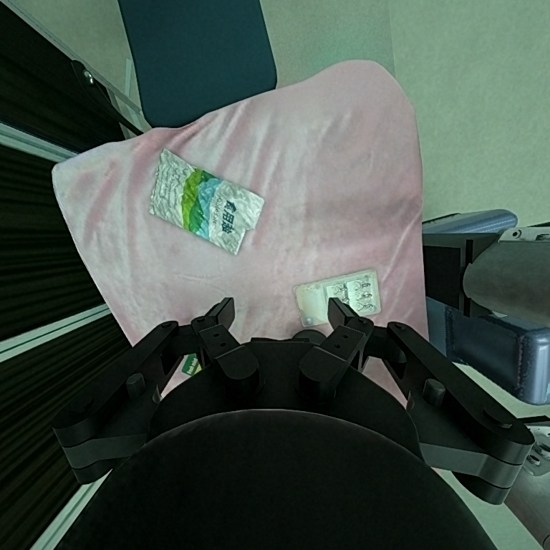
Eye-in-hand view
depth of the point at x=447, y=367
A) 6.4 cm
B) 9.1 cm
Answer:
A)
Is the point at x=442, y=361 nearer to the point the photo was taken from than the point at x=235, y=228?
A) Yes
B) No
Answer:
A)
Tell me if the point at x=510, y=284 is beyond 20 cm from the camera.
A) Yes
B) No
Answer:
A)
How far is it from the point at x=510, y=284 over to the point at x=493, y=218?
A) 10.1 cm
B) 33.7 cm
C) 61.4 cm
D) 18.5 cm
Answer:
C)
